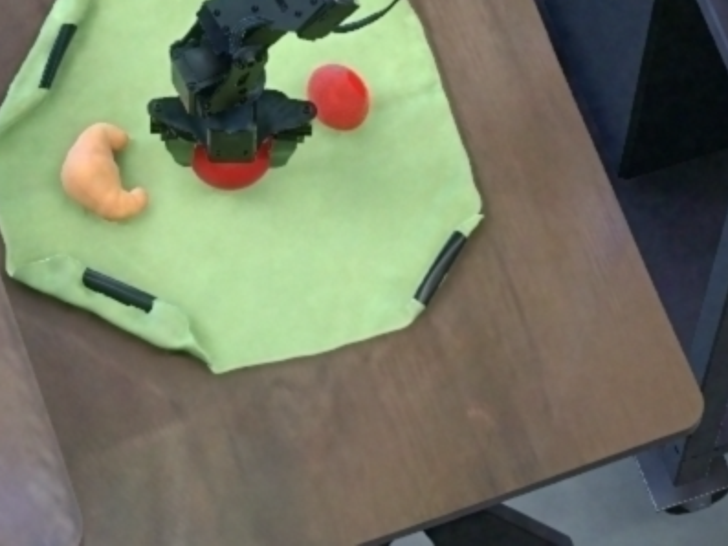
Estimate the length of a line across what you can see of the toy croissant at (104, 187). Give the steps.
Actual span ≈ 6.2 cm
Edges: (85, 130), (116, 221)
Span in the image = sqrt((116 - 85)^2 + (221 - 130)^2) = 96 px
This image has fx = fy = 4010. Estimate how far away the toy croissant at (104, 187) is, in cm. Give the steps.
Depth = focal length * actual span / span in the image = 4010 * 6.2 / 96 = 259.0 cm
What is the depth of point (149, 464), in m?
2.41
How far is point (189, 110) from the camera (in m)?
2.36
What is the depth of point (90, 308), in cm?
244.3
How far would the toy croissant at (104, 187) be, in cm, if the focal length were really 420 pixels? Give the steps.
Depth = focal length * actual span / span in the image = 420 * 6.2 / 96 = 27.1 cm
